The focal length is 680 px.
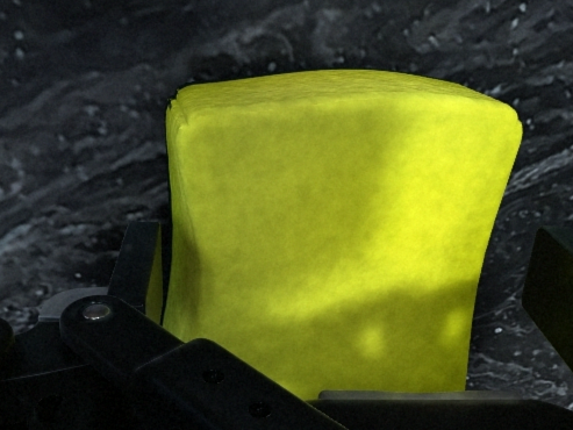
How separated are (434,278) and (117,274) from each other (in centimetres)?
7.5

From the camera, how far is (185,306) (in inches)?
6.20

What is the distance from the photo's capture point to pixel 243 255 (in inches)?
5.69

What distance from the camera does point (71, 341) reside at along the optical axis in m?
0.103

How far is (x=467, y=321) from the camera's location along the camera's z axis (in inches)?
6.61

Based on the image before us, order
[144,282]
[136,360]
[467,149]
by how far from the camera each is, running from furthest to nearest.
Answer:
1. [467,149]
2. [144,282]
3. [136,360]

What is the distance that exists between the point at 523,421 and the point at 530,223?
0.355 feet

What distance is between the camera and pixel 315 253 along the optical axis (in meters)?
0.151

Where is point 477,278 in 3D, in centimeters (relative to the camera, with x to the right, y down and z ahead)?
(4.5, 1.5, 16.3)

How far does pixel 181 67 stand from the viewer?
0.508 feet

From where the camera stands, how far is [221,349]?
93mm

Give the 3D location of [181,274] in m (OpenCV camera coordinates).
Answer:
(-0.025, 0.014, 0.159)

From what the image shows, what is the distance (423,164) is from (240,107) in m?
0.042

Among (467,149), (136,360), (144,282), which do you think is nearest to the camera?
(136,360)

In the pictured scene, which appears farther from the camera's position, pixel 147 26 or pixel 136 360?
pixel 147 26

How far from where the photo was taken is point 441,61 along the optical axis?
0.553 ft

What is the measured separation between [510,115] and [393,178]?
2.8 centimetres

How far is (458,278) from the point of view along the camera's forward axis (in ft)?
0.530

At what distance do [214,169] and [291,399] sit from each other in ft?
0.206

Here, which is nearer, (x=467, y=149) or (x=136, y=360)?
(x=136, y=360)

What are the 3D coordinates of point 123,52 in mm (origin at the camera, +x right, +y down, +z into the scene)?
(-36, -36, 150)

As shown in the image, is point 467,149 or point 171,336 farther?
point 467,149

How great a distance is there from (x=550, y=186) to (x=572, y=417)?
0.106 meters
